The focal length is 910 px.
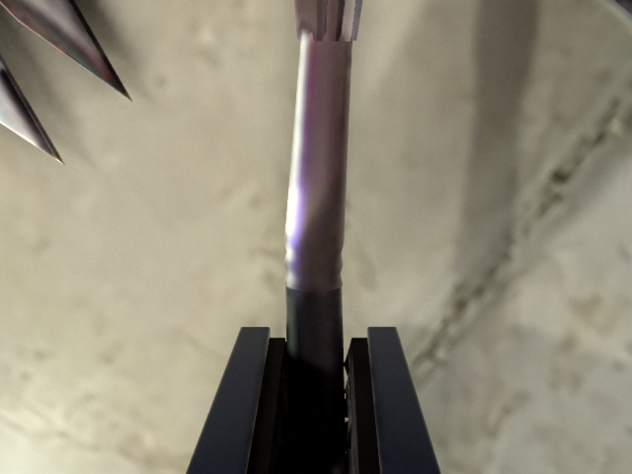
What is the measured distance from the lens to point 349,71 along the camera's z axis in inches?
3.88

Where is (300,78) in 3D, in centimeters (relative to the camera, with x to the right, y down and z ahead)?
(-0.2, -1.7, 9.9)

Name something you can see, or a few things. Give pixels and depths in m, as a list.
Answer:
- paintbrush (313, 213): 0.102 m

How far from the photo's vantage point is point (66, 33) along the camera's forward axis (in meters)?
0.122

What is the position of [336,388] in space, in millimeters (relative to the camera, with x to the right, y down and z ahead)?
(2, 18, 110)

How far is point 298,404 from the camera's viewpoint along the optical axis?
0.111 metres

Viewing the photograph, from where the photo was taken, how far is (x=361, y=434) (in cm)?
8.8

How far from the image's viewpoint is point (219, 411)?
9.2 cm

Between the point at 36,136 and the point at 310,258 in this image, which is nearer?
the point at 310,258

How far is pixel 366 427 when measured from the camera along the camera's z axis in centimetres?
9.0

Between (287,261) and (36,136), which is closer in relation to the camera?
(287,261)

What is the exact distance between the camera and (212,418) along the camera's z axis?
90 mm

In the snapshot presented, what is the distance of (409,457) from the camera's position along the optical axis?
0.271ft

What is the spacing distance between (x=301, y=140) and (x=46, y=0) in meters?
0.045

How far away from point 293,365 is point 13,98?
0.054 m
